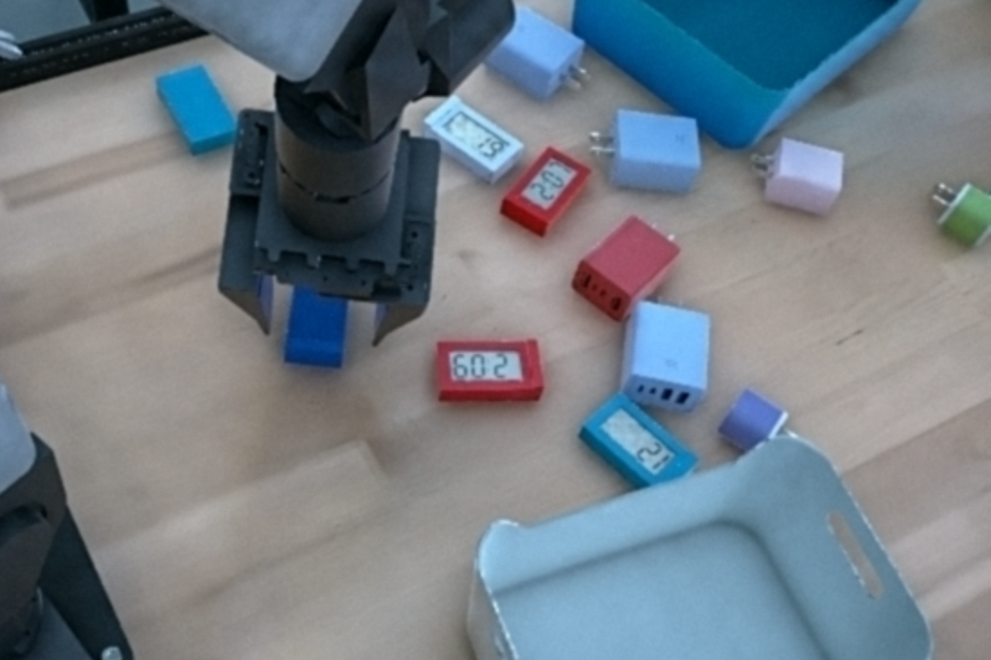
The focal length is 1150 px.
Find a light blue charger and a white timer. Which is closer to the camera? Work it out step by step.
Light blue charger: at (671, 338), depth ≈ 67.8 cm
White timer: at (455, 119), depth ≈ 77.4 cm
Compare the depths: 67.8 < 77.4
Answer: light blue charger
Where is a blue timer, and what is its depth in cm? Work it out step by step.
Location: (616, 428)
Edges: (617, 472), (657, 424)
Size in pixels = √((657 - 617)² + (472 - 424)²) = 62 px
Physical size ≈ 3.6 cm
Depth = focal length · physical size / size in pixels = 1150 · 3.6 / 62 = 66.8 cm
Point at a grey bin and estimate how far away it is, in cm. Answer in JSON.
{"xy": [738, 572], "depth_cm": 63.3}
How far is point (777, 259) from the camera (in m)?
0.759
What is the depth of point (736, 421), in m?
0.660
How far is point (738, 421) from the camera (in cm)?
66.0
